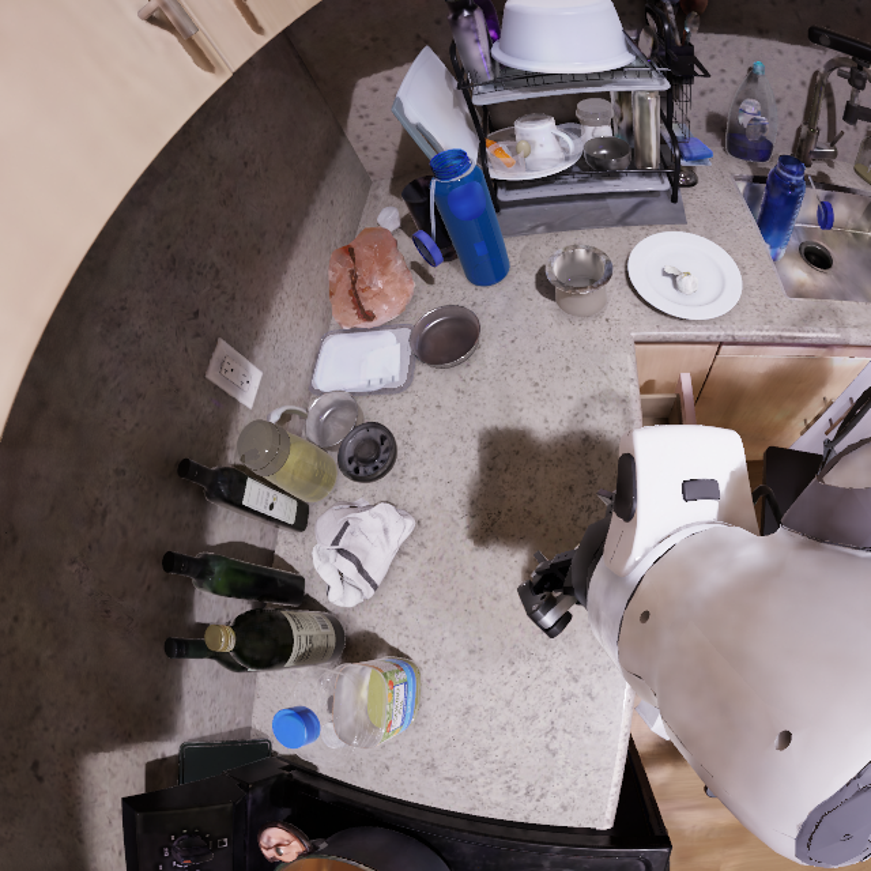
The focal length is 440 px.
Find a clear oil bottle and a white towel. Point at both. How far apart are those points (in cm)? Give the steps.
Clear oil bottle: at (339, 700), depth ≈ 37.9 cm
White towel: at (355, 577), depth ≈ 61.3 cm
Difference across the image ≈ 6.1 cm
Depth difference = 61.3 - 37.9 = 23.4 cm
Total distance = √(difference across the image² + depth difference²) = √(6.1² + 23.4²) = 24.2 cm
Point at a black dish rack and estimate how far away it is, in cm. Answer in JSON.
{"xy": [524, 82], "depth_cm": 65.9}
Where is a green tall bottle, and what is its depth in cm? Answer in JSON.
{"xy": [259, 588], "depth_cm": 58.5}
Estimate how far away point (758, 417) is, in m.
0.914
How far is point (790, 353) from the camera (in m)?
0.660
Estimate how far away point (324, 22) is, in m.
0.648
